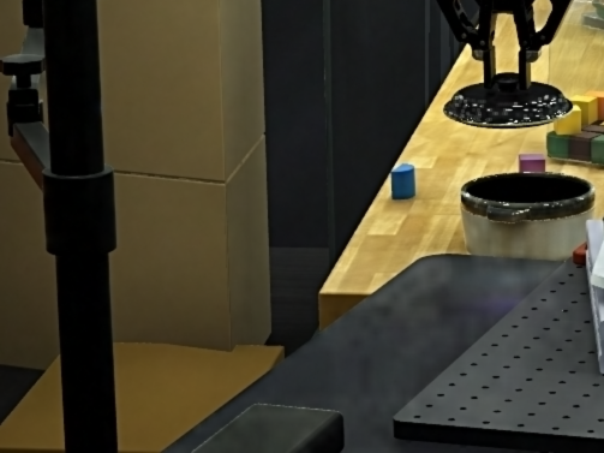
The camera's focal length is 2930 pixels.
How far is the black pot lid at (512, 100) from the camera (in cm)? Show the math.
Real size ≈ 11.3 cm
Edge pixels: (450, 100), (568, 100)
Apparent size = 568 - 450 = 118 px
Depth = focal length × real size / apparent size = 2930 × 11.3 / 118 = 280.6 cm
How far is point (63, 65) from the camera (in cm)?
176.8
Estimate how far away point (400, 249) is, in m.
2.716
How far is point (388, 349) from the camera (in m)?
2.265
